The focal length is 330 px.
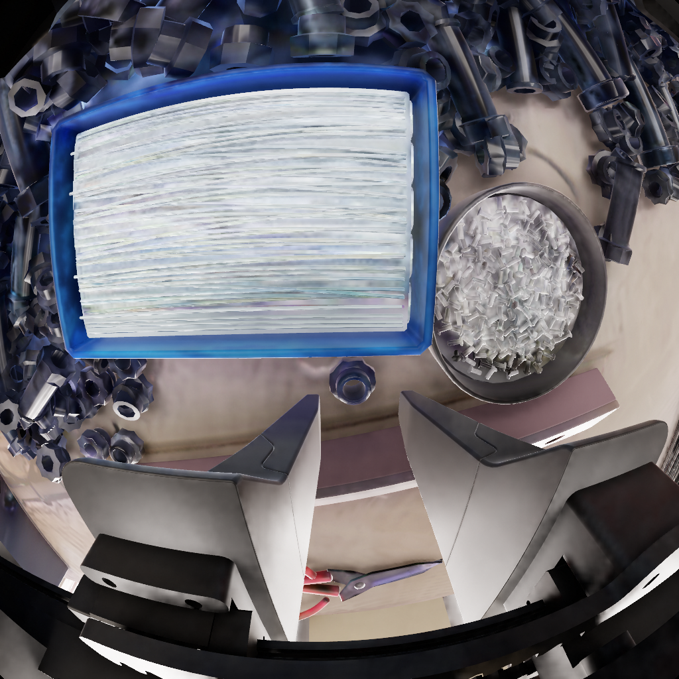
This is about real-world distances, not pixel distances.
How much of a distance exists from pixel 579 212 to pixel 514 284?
41 millimetres

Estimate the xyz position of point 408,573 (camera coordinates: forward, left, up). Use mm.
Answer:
(171, -44, -151)

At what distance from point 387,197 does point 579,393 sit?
0.134 metres

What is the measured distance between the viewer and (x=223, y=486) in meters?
0.032

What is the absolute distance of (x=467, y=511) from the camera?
6.0 cm

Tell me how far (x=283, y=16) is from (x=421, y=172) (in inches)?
2.68

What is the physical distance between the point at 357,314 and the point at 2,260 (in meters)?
0.167

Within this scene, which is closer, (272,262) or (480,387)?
(272,262)

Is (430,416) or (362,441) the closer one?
(430,416)

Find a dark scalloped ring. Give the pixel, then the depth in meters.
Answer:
(354, 371), 0.120 meters

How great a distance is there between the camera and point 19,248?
86 mm

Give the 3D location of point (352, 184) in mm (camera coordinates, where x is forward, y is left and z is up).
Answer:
(73, -3, 37)

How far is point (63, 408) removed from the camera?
0.373ft

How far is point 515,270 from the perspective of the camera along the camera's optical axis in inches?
4.62

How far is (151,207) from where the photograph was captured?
7.3cm

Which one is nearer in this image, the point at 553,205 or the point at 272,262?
the point at 272,262

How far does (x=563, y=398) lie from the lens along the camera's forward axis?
0.131 meters

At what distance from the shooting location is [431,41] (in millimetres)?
75
